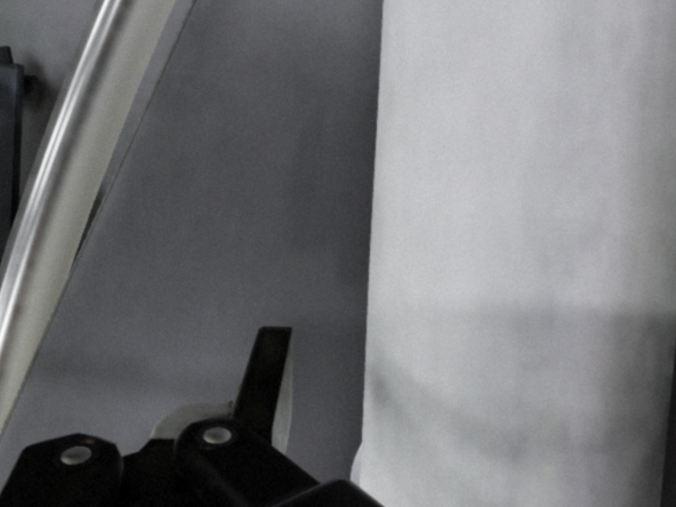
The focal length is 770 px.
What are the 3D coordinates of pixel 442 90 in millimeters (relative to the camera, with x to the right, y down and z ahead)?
(19, -30, 139)

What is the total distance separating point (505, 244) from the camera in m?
0.14

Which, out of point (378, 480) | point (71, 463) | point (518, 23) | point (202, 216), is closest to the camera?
point (71, 463)

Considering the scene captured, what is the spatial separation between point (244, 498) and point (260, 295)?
110 millimetres

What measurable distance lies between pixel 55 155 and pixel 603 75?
0.21 metres

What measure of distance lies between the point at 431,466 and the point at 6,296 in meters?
0.20

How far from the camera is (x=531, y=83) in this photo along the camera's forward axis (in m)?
0.13

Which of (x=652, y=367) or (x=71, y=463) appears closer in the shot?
(x=71, y=463)

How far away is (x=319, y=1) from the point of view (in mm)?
194

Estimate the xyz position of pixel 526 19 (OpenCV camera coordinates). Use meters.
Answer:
(0.032, -0.040, 0.130)

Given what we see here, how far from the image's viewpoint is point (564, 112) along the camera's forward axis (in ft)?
0.43

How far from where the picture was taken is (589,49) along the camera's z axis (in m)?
0.13

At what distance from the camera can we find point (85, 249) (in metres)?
0.20

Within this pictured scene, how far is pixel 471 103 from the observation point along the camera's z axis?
0.445 ft

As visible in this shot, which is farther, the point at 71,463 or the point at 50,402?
the point at 50,402

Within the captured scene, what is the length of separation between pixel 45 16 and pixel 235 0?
98.0 cm

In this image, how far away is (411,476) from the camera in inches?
5.87

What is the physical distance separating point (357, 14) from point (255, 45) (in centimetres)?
2.7

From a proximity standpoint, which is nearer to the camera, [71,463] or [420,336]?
[71,463]

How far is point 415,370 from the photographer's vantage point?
147mm

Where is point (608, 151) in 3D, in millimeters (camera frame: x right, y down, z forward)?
(46, -18, 132)

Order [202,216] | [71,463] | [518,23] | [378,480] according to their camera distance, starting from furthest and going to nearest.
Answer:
[202,216]
[378,480]
[518,23]
[71,463]

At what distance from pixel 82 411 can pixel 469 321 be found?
12.2 centimetres
